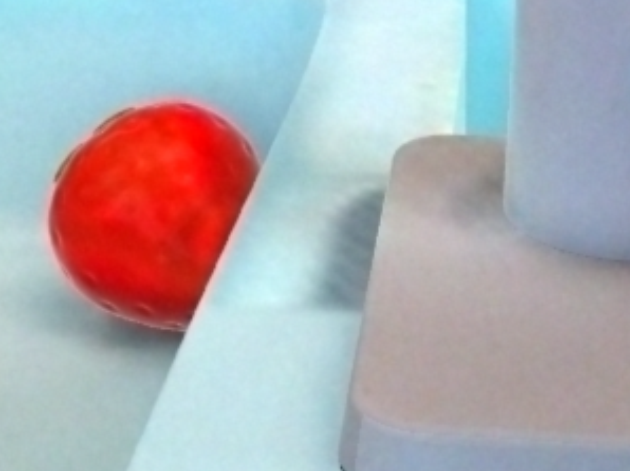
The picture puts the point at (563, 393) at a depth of 0.17 m.
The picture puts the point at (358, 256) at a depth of 0.21 m.
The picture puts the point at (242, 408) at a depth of 0.18 m.
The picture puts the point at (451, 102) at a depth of 0.26 m.
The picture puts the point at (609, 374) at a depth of 0.17 m.
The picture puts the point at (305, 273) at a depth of 0.21 m.
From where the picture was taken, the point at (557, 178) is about 0.19 m away.
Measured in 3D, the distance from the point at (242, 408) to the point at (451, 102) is 0.10 m.
